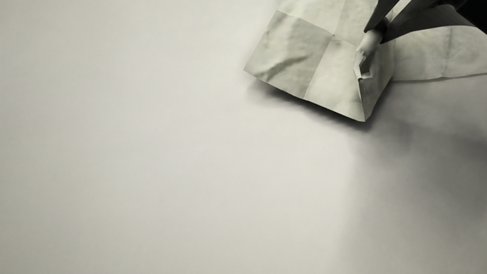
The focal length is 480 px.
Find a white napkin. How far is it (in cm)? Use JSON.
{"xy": [352, 71], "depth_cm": 33.1}
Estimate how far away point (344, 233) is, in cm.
29.8
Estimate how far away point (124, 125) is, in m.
0.343
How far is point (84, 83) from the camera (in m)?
0.362
